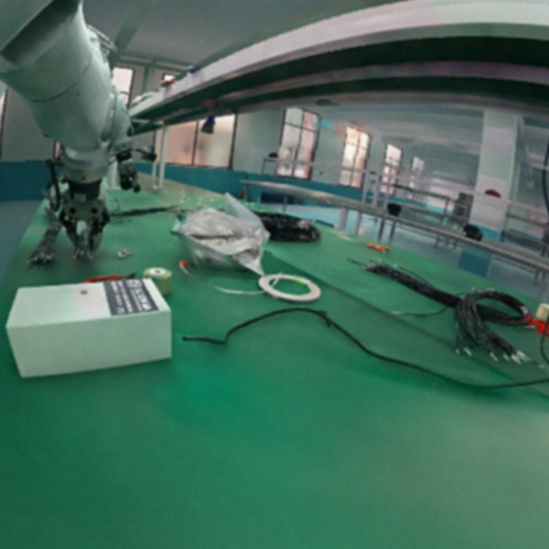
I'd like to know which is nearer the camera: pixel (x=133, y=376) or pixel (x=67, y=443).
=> pixel (x=67, y=443)
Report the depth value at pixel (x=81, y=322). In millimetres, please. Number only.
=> 232
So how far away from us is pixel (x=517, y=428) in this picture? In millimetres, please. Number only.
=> 231
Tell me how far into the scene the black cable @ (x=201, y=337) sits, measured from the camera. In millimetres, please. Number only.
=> 319
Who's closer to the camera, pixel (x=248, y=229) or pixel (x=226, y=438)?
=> pixel (x=226, y=438)
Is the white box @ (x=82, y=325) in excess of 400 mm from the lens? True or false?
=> false
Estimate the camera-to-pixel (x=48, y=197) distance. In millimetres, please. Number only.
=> 354
